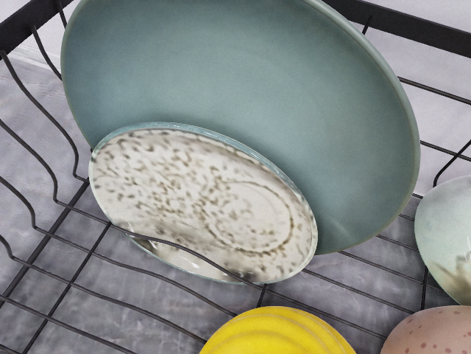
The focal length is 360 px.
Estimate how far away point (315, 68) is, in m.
0.172
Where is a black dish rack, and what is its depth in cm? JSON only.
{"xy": [22, 18], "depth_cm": 20.7}
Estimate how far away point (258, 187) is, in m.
0.231
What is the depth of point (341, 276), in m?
0.302
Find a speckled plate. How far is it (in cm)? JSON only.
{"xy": [194, 202], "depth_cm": 25.6}
